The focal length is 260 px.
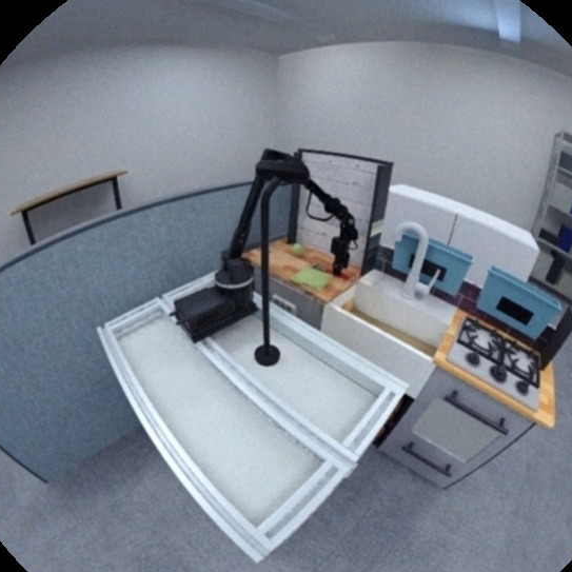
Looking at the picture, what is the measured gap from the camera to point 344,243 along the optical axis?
725mm

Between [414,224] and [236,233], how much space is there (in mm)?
464

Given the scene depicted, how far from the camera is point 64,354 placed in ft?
1.850

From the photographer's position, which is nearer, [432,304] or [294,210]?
[432,304]

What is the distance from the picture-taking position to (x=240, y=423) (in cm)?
43.6

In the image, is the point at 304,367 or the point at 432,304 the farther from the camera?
the point at 432,304

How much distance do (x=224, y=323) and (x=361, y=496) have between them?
739 millimetres

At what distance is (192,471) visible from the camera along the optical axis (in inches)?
12.40

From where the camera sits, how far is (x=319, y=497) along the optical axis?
0.289 meters

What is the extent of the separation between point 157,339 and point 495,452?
976mm

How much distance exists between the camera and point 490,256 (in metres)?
0.961

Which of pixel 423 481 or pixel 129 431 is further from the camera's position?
pixel 129 431

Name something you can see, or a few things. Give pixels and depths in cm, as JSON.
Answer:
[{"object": "tap spout", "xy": [414, 227], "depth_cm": 63.4}, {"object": "oven door", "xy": [454, 447], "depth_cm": 55.0}]

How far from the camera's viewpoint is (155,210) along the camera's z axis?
26.59 inches

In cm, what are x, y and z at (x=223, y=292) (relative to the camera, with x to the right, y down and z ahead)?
(-14.6, 1.4, 60.0)

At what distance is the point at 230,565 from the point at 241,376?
655 mm

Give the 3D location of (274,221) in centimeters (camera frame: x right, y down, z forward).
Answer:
(-4.8, -26.4, 105.0)

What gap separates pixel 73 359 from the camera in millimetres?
589
